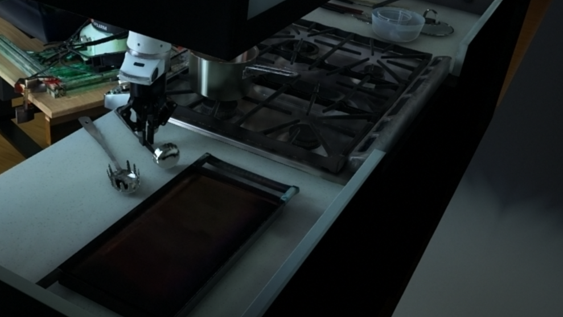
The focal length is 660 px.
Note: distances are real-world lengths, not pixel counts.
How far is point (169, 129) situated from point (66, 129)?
0.610m

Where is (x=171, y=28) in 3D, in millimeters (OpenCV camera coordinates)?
(-96, -114, 576)

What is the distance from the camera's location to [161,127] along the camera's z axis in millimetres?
1516

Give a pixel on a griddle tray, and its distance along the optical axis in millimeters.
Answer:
[170, 234], 1153 millimeters

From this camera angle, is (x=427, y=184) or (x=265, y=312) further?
(x=427, y=184)

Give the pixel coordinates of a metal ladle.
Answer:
[168,157]

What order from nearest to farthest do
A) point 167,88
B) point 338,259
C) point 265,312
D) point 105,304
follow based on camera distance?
point 265,312 < point 105,304 < point 338,259 < point 167,88

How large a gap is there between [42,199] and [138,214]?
19.6cm

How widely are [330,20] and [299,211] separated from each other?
1.167m

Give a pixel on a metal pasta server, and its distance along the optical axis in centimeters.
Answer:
[130,177], 131.6 centimeters

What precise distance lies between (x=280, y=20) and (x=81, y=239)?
67.7 centimetres

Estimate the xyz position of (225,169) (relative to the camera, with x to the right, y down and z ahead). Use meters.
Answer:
(-0.116, 0.022, 1.367)

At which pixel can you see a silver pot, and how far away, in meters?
(212, 77), 1.527 meters

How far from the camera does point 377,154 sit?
1.325 m

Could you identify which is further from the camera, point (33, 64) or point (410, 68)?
point (33, 64)

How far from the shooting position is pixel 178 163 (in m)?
1.394

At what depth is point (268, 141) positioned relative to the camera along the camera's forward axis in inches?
56.89

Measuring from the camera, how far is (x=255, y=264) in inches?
45.22

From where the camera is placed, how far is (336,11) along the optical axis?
93.46 inches

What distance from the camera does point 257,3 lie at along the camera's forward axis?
0.614m

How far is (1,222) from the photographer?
1158 millimetres
